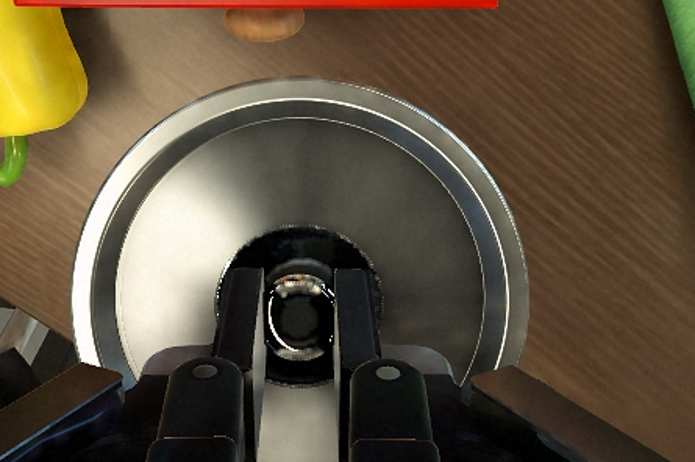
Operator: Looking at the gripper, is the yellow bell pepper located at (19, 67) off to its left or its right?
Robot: left
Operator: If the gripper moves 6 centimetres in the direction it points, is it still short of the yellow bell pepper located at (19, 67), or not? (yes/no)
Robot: Yes
